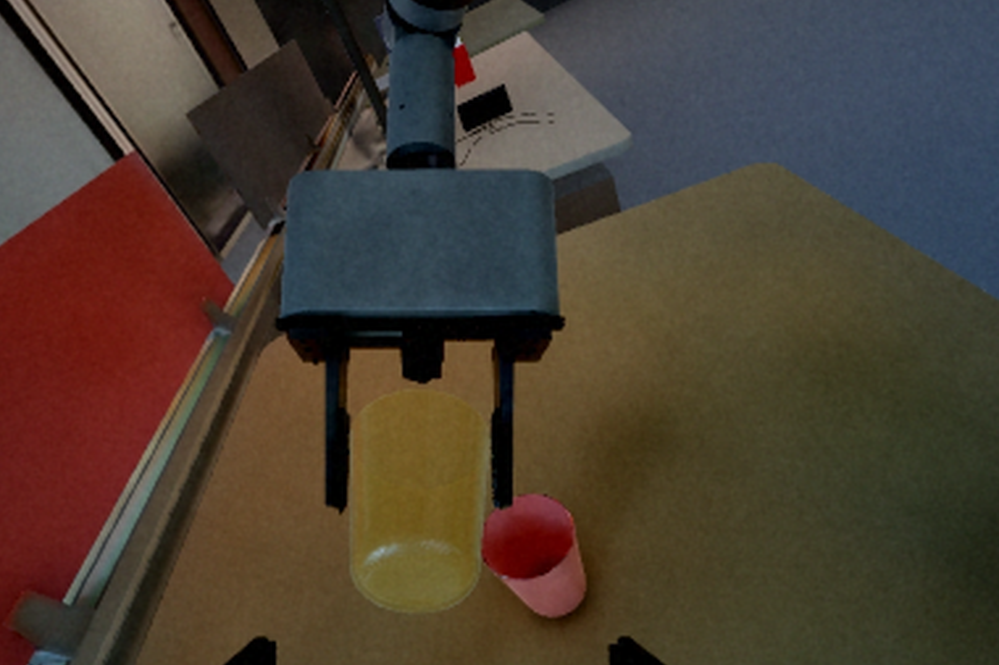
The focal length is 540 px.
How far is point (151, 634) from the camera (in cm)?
62.2
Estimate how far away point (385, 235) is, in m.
0.29
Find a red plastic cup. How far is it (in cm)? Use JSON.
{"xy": [545, 550], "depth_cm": 47.4}
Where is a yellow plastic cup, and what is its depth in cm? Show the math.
Position in the image: (445, 437)
Opposite edges: (420, 389), (420, 612)
Apparent span = 612 - 389 = 223 px
Real span ≈ 10.0 cm
Distance from the camera = focal length * real span / apparent span = 540 * 10.0 / 223 = 24.2 cm
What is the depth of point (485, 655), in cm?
44.5
